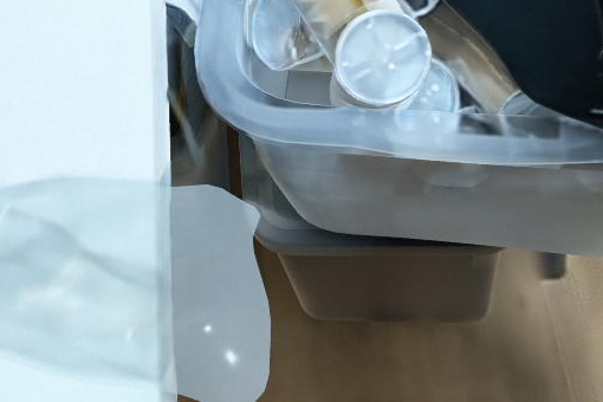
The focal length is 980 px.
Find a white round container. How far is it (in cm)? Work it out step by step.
Position in the image: (376, 41)
Opposite edges: (374, 110), (390, 9)
Span in pixels = √((390 - 374)² + (110 - 9)²) = 102 px
Physical span ≈ 6.5 cm
Depth = focal length × physical span / span in pixels = 980 × 6.5 / 102 = 62.5 cm
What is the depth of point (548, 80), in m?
0.590
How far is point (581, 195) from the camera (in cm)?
73.6
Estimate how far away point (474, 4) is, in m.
0.610
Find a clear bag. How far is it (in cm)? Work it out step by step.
Position in the image: (39, 255)
Opposite edges: (93, 383), (104, 179)
Span in pixels = √((104 - 93)² + (383 - 179)²) = 204 px
Physical span ≈ 11.5 cm
Depth = focal length × physical span / span in pixels = 980 × 11.5 / 204 = 55.2 cm
